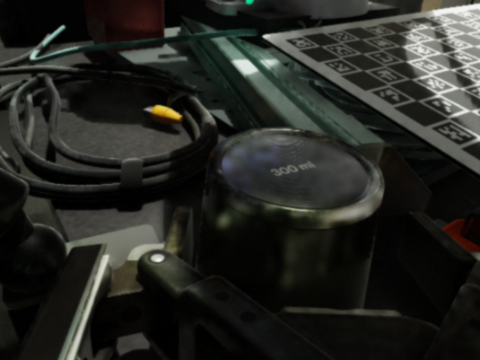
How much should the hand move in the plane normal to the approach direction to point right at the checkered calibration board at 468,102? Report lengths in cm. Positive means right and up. [11, 4]
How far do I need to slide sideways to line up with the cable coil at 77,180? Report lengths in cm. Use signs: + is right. -12
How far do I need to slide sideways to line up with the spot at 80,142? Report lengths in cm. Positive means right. -14
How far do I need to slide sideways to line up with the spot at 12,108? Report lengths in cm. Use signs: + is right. -19
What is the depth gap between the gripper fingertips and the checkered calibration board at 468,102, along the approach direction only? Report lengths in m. 0.07
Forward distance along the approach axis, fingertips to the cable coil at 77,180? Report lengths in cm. 5
